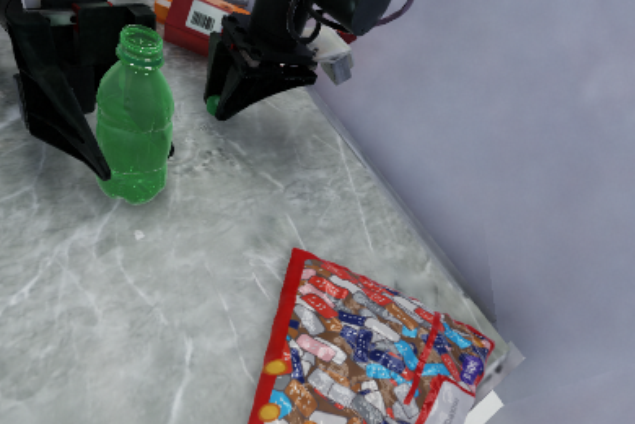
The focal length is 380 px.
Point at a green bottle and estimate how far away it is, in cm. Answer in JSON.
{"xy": [134, 90], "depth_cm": 27.4}
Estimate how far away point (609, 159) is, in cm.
35.1
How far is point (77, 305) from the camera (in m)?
0.295
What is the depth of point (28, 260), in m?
0.301
